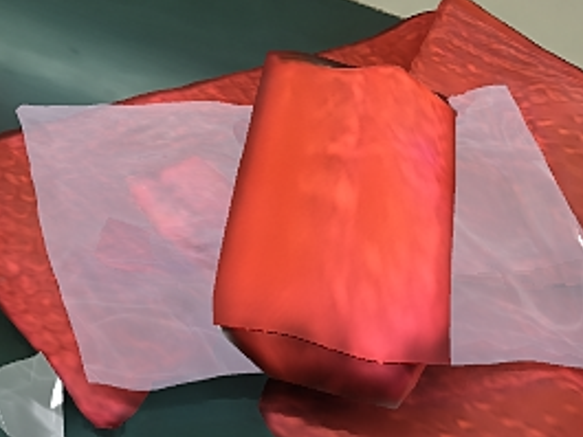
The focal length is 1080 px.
Q: How far does the camera sit from the clear plastic scrap at [27, 409]? Tell me briefly.
A: 14.2 inches or so.
Q: How far does the camera sit from pixel [491, 62]? Tell me briefly.
A: 21.9 inches or so.
Q: How far does the camera sit from pixel [375, 117]? Tell me briefly.
A: 18.5 inches or so.
